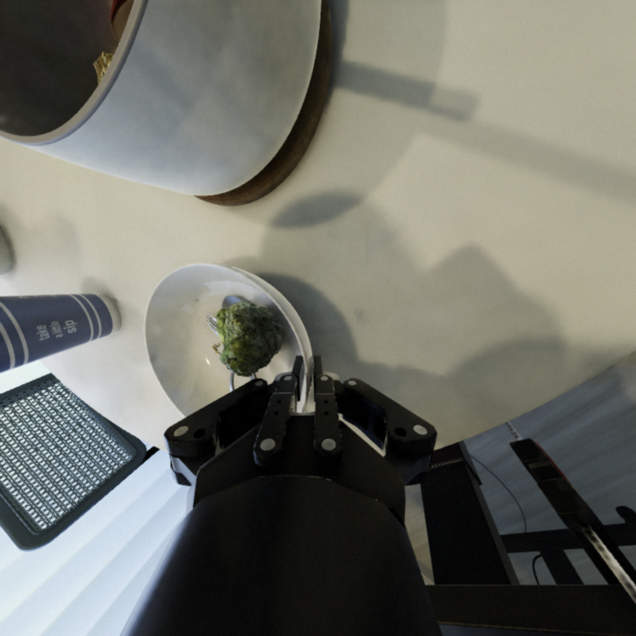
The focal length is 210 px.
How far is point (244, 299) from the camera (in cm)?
21.3
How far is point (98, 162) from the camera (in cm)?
10.7
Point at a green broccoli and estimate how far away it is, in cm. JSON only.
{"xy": [255, 343], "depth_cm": 16.6}
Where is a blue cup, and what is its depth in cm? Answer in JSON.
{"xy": [25, 344], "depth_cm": 21.7}
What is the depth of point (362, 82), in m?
0.148
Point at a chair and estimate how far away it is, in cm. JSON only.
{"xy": [16, 522], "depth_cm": 49.8}
